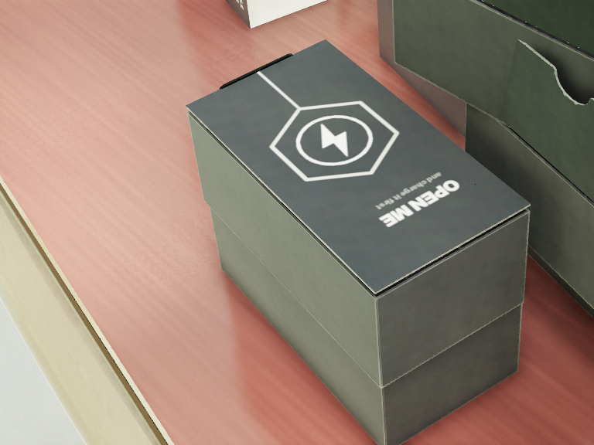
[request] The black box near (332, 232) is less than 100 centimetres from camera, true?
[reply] Yes
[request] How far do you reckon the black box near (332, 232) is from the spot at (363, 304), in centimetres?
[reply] 3.9 centimetres
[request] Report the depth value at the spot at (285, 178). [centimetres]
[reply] 62.4 centimetres
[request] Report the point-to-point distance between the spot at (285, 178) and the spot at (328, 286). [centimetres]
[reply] 6.0 centimetres
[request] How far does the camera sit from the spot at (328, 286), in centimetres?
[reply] 61.2 centimetres
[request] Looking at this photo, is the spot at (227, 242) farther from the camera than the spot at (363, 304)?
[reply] Yes
